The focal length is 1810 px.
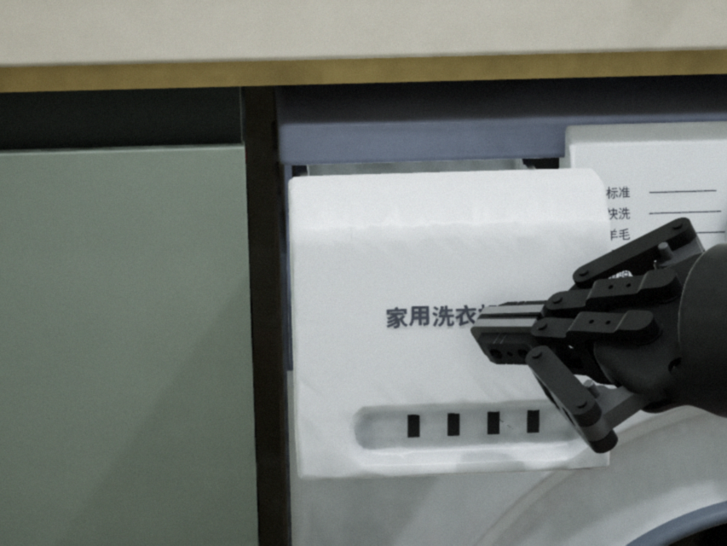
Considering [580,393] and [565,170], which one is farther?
[565,170]

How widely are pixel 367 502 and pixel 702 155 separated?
0.903 ft

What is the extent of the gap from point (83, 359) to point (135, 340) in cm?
3.1

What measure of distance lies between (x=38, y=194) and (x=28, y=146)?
0.027 meters

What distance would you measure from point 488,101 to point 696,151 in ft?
0.421

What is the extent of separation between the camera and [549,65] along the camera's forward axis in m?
0.993

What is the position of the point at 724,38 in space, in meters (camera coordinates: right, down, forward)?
(0.196, -0.127, 0.979)

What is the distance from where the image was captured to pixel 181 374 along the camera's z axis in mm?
1032

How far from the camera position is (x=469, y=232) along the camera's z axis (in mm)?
875

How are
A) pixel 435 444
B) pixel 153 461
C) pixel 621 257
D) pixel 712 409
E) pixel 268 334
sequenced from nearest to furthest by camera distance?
1. pixel 712 409
2. pixel 621 257
3. pixel 435 444
4. pixel 153 461
5. pixel 268 334

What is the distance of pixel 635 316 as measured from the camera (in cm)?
77.7

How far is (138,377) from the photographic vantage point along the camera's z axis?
1.031 meters

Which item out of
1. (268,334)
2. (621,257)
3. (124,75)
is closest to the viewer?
(621,257)

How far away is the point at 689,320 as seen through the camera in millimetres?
741

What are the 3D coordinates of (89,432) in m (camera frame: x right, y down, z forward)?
(-0.157, 0.091, 1.038)

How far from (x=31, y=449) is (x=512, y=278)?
1.058 feet

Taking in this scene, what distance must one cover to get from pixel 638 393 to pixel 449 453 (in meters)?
0.165

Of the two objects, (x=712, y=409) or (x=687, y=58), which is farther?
(x=687, y=58)

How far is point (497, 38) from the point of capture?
971mm

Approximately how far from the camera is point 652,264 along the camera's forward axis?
2.712 ft

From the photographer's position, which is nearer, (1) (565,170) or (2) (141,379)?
(1) (565,170)

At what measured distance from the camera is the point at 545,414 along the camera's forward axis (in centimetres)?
90.5

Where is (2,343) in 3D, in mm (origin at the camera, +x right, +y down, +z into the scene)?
(-203, 40, 1020)
